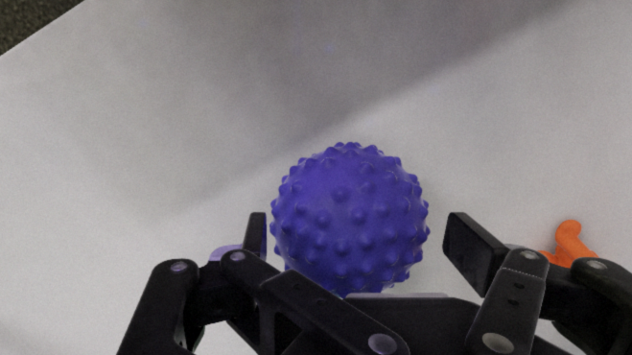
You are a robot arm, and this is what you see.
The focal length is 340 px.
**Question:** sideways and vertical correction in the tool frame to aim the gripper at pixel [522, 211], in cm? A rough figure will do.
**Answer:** In the gripper frame, pointing the fingers straight at pixel [522, 211] calls for a shift of 13 centimetres to the right and 2 centimetres down.

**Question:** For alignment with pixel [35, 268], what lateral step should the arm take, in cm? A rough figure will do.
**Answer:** 21 centimetres to the left to line up with pixel [35, 268].

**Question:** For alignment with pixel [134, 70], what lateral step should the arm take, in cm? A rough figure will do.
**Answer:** 12 centimetres to the left to line up with pixel [134, 70].

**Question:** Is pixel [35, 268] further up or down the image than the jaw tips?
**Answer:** Pixel [35, 268] is further down in the image.

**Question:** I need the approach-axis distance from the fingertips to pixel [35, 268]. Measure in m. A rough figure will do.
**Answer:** Looks like 0.06 metres.

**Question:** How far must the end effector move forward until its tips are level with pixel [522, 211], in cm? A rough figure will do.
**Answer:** Looks like 6 centimetres.

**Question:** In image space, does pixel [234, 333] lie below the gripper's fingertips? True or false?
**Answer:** True.

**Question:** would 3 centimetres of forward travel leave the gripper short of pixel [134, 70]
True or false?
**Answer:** true

